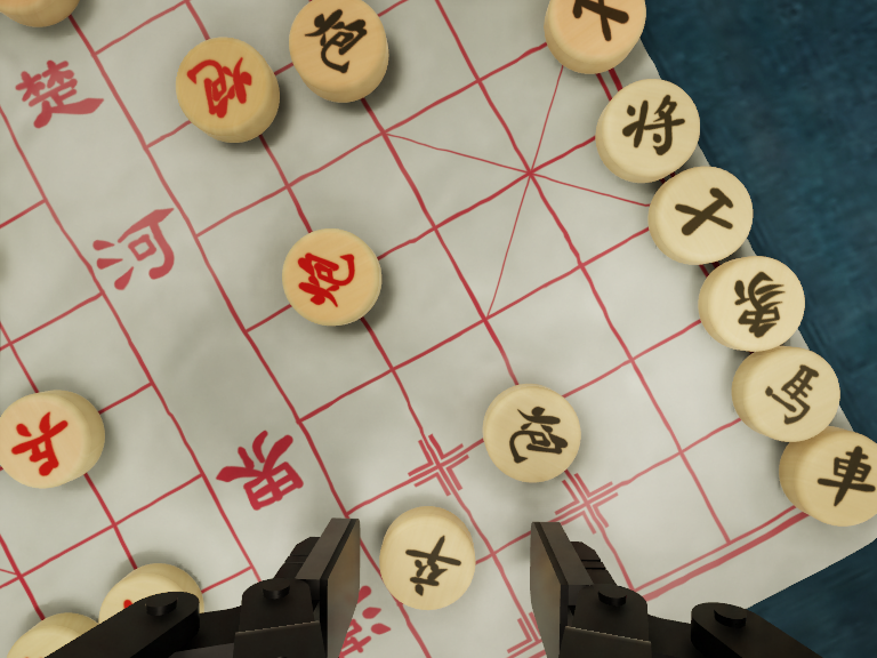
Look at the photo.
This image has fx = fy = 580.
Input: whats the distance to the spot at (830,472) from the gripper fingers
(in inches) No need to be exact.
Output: 4 inches.
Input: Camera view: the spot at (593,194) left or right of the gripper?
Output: Right.
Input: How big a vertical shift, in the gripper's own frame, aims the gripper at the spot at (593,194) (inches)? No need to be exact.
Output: Up 4 inches.
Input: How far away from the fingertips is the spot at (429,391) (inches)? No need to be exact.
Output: 2 inches.
